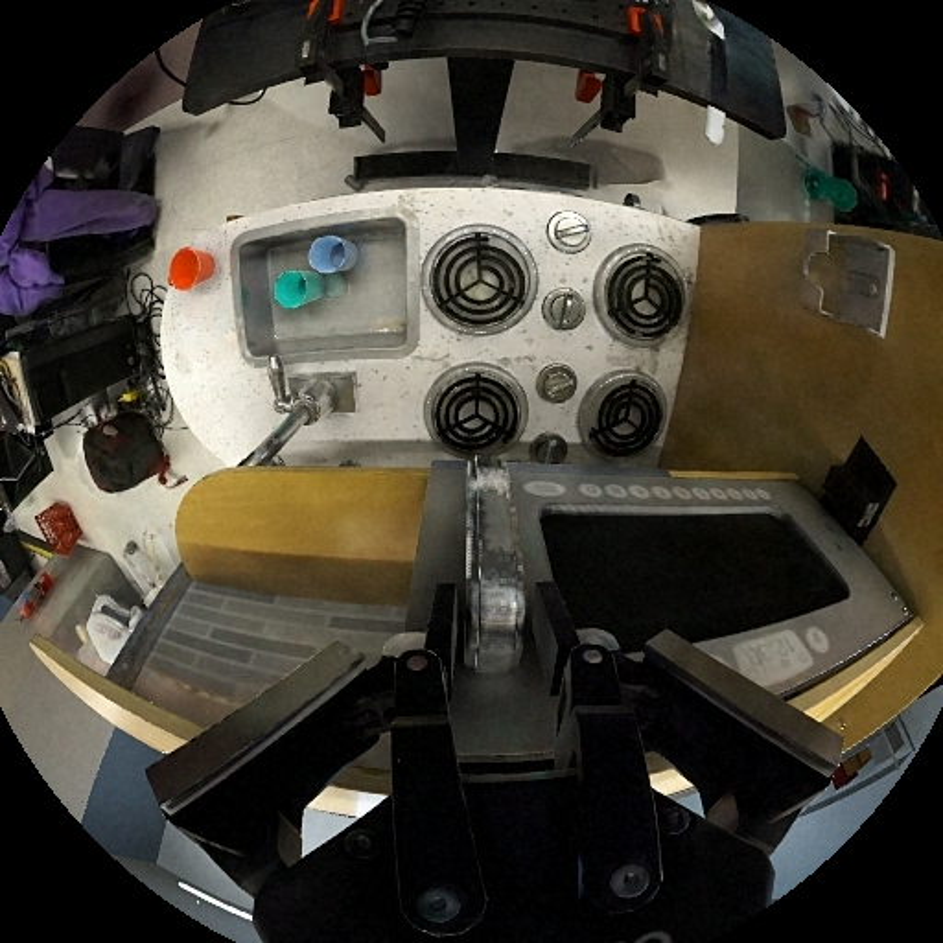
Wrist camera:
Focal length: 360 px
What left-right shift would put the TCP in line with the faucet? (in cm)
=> 19.2 to the left
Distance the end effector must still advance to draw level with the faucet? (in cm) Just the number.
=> 20.1
